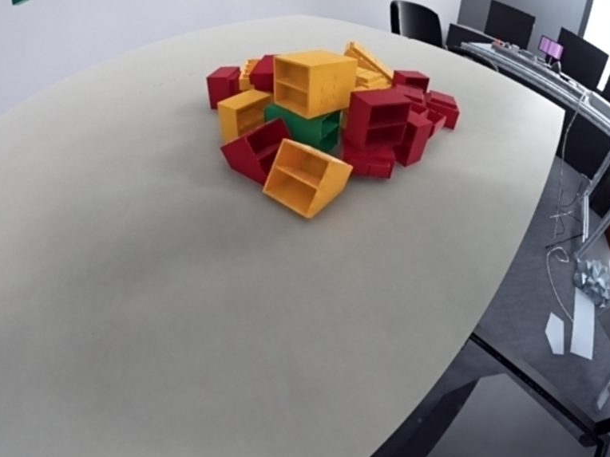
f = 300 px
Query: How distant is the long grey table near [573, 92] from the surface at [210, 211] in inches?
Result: roughly 66 in
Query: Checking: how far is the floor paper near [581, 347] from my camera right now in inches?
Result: roughly 33 in
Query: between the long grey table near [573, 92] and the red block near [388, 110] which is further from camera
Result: the long grey table
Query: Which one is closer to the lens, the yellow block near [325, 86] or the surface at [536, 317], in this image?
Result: the yellow block near [325, 86]
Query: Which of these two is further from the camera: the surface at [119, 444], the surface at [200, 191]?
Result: the surface at [200, 191]
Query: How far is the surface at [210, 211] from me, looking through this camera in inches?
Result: roughly 6 in
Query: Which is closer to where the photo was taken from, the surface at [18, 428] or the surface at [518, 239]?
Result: the surface at [18, 428]
